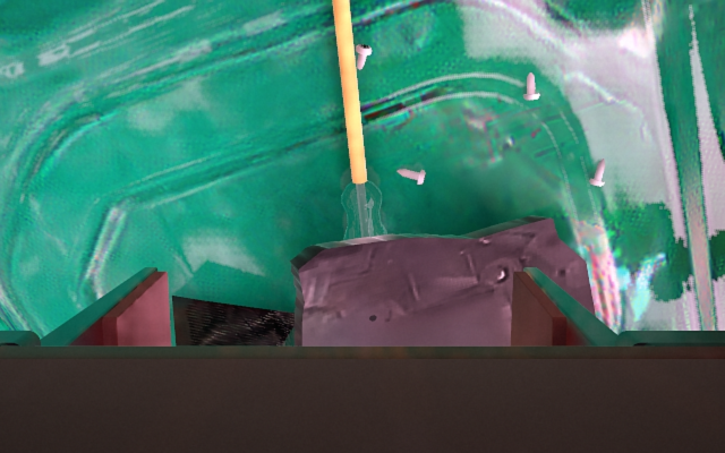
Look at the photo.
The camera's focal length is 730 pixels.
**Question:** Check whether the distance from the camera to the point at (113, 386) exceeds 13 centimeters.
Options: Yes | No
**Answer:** No

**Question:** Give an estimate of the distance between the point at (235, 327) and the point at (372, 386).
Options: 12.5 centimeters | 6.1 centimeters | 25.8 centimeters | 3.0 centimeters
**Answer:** 25.8 centimeters

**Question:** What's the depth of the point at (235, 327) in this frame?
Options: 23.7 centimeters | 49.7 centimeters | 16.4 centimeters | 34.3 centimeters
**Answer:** 34.3 centimeters

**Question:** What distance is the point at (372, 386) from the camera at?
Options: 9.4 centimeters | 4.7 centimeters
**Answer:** 9.4 centimeters

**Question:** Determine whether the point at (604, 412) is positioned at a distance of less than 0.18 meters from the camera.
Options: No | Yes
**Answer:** Yes

